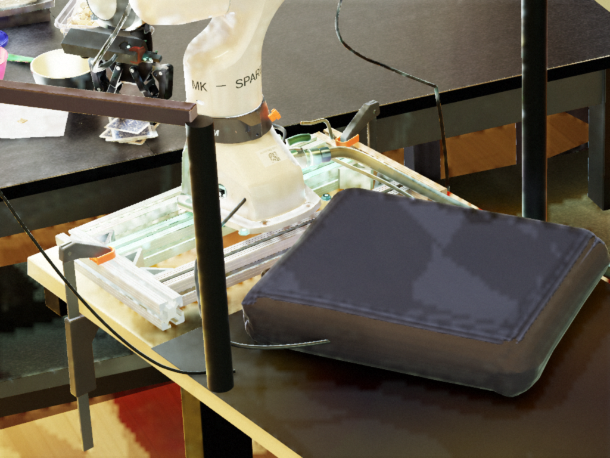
With point (403, 261) set to zero depth, point (5, 52) sits at 0.74m.
With the black case at pixel (415, 302) set to zero depth, point (226, 448) sits at 0.64m.
Measured from the camera, point (186, 256) is 3.32m away.
Point (71, 380) lies at roughly 3.29m from the camera.
